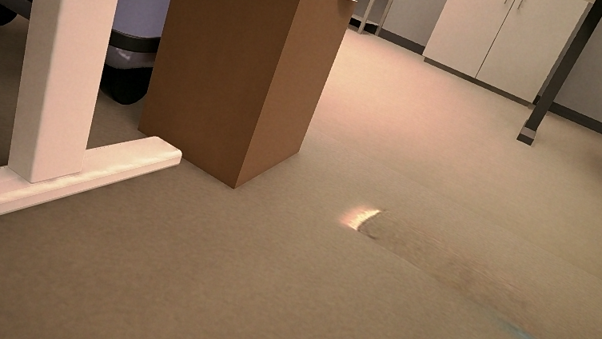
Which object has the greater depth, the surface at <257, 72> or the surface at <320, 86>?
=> surface at <320, 86>
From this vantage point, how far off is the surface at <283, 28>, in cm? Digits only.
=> 80.2
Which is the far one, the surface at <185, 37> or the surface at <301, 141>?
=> surface at <301, 141>
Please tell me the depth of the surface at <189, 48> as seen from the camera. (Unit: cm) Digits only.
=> 89.2
